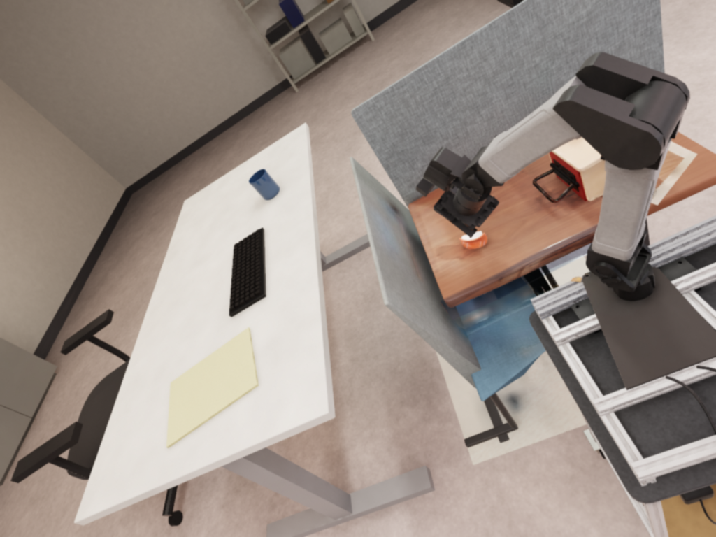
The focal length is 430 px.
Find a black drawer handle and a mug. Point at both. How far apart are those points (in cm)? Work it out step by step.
Black drawer handle: at (573, 180), depth ≈ 92.1 cm
Mug: at (259, 184), depth ≈ 161.9 cm
Offset across the image ≈ 85.2 cm
Depth offset = 161.9 - 92.1 = 69.8 cm
Distance = √(offset across the image² + depth offset²) = √(85.2² + 69.8²) = 110.1 cm
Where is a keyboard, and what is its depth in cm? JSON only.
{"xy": [253, 265], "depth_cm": 137.6}
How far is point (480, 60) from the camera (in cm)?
101.6
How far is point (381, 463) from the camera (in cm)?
154.1
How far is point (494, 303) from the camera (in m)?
1.131
